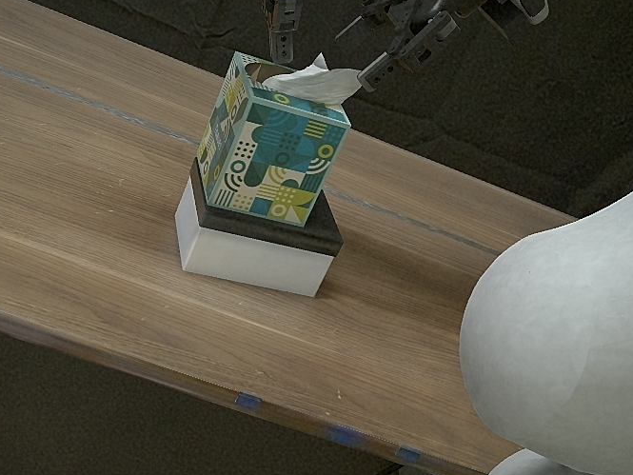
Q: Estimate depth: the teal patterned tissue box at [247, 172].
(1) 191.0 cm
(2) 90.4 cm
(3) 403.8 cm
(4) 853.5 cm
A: 2
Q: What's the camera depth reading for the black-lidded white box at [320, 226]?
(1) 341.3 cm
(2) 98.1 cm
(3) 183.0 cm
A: 2
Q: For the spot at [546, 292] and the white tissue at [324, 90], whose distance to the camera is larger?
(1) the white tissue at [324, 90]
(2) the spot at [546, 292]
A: 1
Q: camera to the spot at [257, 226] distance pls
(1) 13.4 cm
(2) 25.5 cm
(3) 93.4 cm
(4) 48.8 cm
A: 3
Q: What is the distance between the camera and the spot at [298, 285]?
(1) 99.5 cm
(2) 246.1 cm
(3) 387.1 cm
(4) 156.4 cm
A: 1
